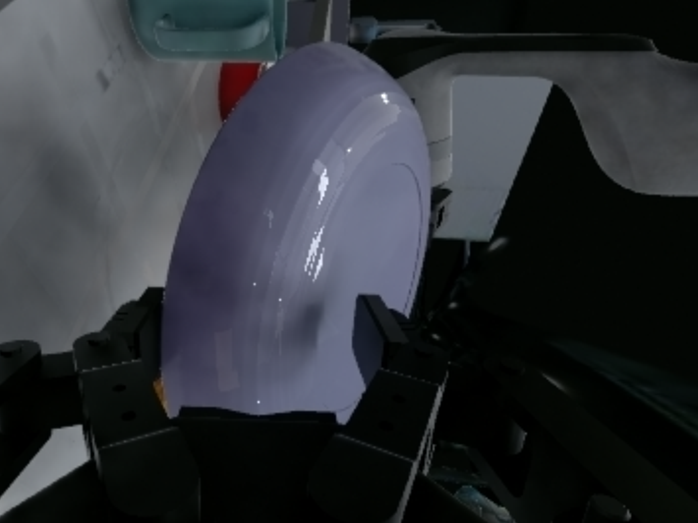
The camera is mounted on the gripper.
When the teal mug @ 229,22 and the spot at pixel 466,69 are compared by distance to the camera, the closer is the teal mug @ 229,22.
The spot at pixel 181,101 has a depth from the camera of 39 cm.
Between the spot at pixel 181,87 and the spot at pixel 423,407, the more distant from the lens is the spot at pixel 181,87.
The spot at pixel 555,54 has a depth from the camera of 45 cm.
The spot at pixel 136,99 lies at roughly 30 cm from the camera.
